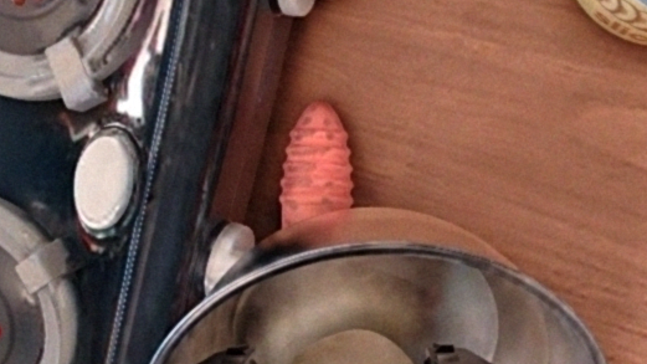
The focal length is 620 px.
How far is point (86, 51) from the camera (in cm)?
17.3
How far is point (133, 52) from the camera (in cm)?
17.5
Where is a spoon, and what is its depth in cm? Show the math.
Position in the image: (313, 173)
Edge pixels: (283, 165), (348, 161)
Apparent size = sqrt((348 - 283)^2 + (165 - 161)^2) = 65 px
Physical size: about 2.1 cm
Depth = focal length * physical size / apparent size = 620 * 2.1 / 65 = 20.0 cm
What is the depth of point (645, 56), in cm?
18.6
